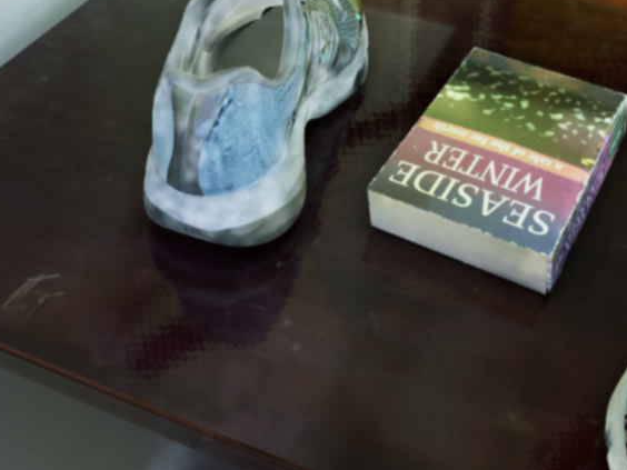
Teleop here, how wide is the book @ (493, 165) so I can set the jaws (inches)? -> 4.5 in
